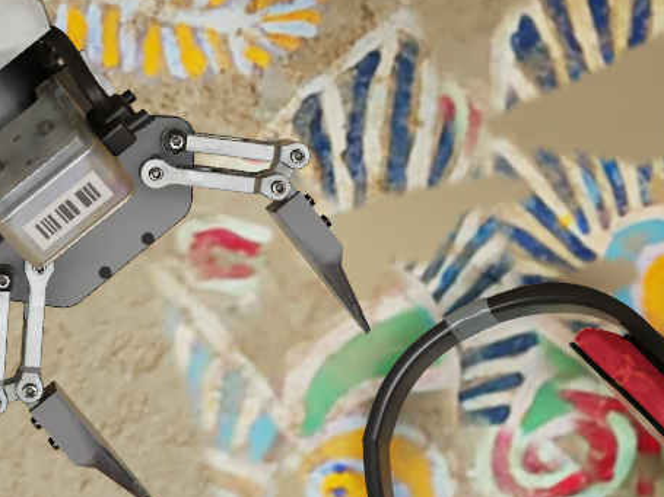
How much distance separates the camera from the surface at [5, 159]? Measure in centimeters. Round it.
Answer:
Close to 50 centimetres.
I'd like the distance from the camera to the surface at [31, 241]. Measure in centimeters. Round it.
Answer:
I'd say 49 centimetres.
depth of the surface at [75, 424]
Measure in centimeters. Round it.
Answer:
Roughly 56 centimetres.
Estimate the camera's range to the surface at [67, 108]. Measure in centimeters. Round it.
Answer:
I'd estimate 51 centimetres.
